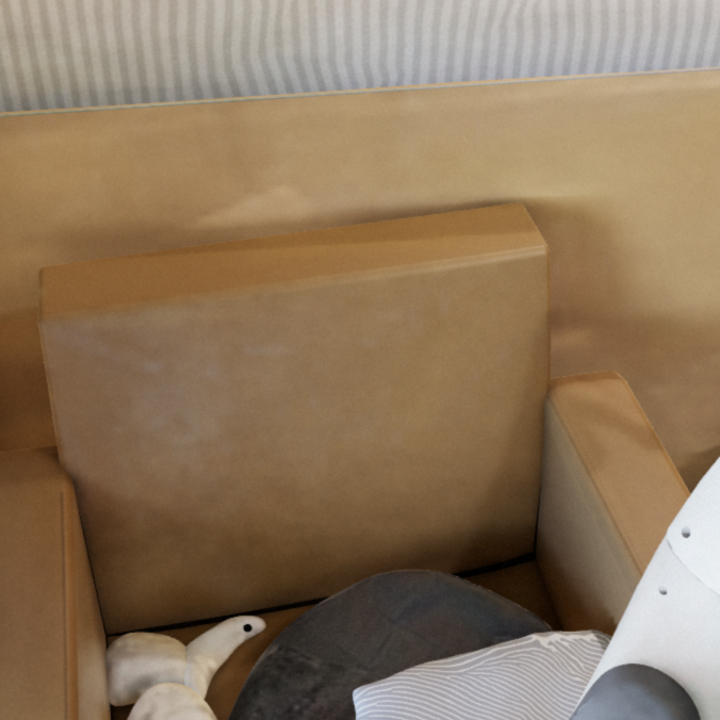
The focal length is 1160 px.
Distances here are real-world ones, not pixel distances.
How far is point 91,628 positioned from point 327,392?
1.202ft

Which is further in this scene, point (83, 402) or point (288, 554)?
point (288, 554)

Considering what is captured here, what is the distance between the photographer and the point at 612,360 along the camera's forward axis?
1.592 meters

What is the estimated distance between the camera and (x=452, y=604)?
1.294m

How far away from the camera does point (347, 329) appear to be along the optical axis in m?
1.285

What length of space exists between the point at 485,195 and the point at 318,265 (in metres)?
0.239

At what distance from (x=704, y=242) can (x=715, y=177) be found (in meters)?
0.095

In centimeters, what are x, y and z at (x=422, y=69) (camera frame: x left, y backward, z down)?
(-6.8, -128.4, -32.0)

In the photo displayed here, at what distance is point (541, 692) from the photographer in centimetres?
114.1

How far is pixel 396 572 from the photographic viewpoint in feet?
4.409

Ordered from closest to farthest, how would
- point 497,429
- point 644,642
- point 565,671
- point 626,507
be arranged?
point 644,642 → point 565,671 → point 626,507 → point 497,429

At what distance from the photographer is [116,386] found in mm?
1249

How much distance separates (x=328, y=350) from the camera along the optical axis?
1.285 meters

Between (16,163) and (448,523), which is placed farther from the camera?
(448,523)

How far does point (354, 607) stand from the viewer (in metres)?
1.305

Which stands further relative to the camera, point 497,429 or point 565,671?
point 497,429

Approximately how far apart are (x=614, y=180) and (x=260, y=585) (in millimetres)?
651

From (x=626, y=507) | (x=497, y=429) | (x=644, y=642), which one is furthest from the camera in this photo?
(x=497, y=429)

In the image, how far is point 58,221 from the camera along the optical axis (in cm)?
134.3

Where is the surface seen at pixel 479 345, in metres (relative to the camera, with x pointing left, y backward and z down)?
(-0.136, -1.327, -0.016)

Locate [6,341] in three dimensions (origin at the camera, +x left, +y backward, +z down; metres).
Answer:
(0.449, -1.448, -0.024)

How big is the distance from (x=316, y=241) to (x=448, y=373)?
21.4 cm

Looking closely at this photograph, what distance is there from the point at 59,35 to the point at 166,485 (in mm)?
500
